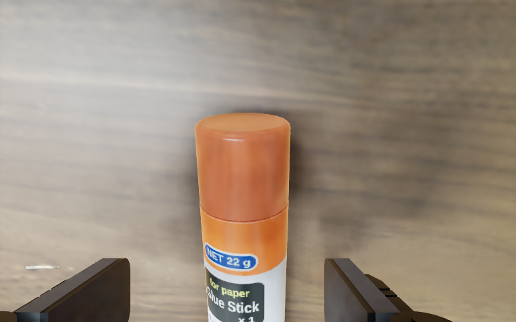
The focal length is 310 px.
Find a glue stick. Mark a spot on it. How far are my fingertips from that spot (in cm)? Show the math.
Where the fingertips would meet: pixel (226, 291), depth ≈ 9.5 cm
Glue stick: pixel (233, 263), depth ≈ 8.8 cm
Forward = object depth - fingertip depth = 8.8 - 9.5 = -0.7 cm
Right of the fingertips ≈ 0.3 cm
Down from the fingertips ≈ -1.1 cm
Distance = √(forward² + right² + down²) = √((-0.7)² + 0.3² + (-1.1)²) = 1.3 cm
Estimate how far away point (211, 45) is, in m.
0.094
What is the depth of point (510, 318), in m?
0.130
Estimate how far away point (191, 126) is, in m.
0.103
